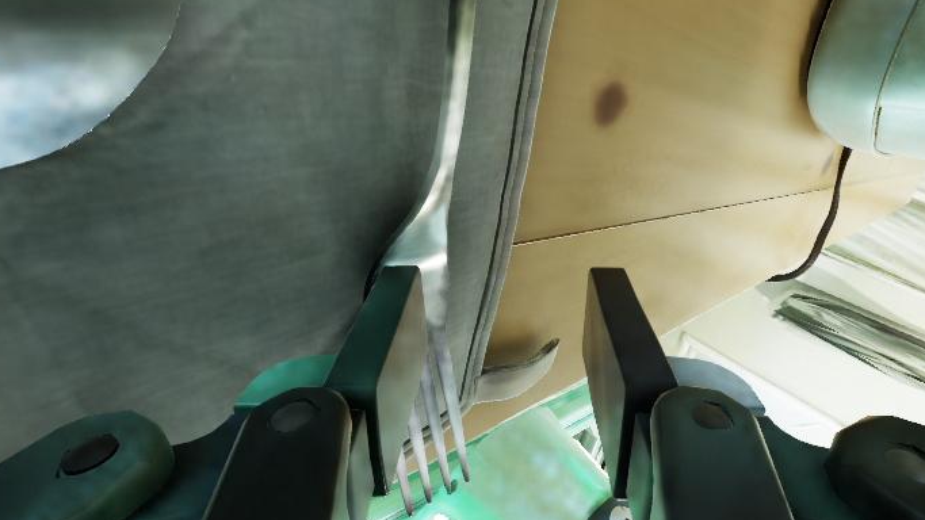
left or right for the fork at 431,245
Confirmed: left.
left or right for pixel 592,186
Confirmed: right.
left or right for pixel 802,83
Confirmed: right.
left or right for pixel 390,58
Confirmed: left.
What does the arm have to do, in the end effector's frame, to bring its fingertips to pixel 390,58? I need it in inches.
Measured from the fingertips in gripper coordinates, pixel 390,58 lies 0.8 in to the left, 1.9 in up and 0.2 in forward.
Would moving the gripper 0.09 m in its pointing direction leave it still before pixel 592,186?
Nope.
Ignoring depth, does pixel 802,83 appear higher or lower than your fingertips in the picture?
Pixel 802,83 is higher in the picture.
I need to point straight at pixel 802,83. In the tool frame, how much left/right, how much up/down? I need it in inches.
It's 6.8 in to the right and 1.0 in up.
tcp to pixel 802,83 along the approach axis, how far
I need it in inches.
8.1 in from the fingertips.
